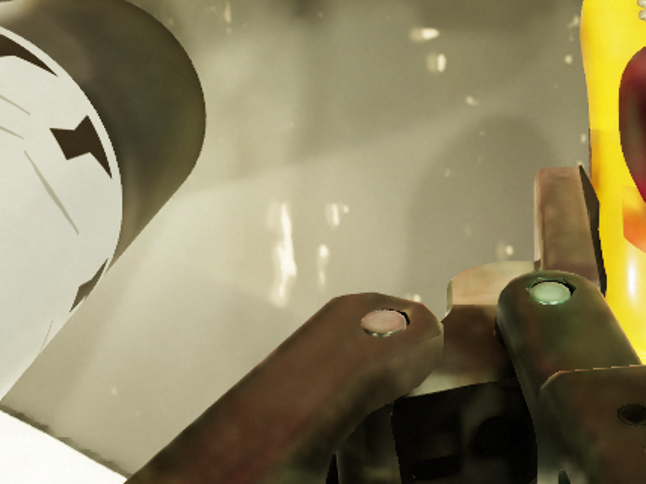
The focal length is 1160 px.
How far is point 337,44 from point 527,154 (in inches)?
2.09

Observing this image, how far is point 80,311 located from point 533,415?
0.232 metres

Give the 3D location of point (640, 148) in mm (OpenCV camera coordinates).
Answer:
(46, -14, 165)

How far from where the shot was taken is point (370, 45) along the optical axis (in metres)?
0.277

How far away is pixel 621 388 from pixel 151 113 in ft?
0.569

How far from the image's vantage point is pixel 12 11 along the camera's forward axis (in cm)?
24.7

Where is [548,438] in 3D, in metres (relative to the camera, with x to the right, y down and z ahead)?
(0.021, 0.018, 0.105)

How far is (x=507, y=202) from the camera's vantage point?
28.2cm

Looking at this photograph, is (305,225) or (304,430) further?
(305,225)

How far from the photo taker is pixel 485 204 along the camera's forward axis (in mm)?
284

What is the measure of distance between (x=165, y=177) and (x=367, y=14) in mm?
61

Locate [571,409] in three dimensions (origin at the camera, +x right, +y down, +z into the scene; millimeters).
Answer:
(21, 15, 99)

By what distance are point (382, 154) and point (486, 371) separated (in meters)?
0.167

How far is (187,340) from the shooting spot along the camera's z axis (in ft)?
1.051

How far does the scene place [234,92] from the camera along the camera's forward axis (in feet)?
0.955

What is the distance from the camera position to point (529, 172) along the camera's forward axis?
0.911ft

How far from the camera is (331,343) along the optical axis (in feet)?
0.394

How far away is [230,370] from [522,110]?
109mm

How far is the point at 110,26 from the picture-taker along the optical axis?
0.265 meters
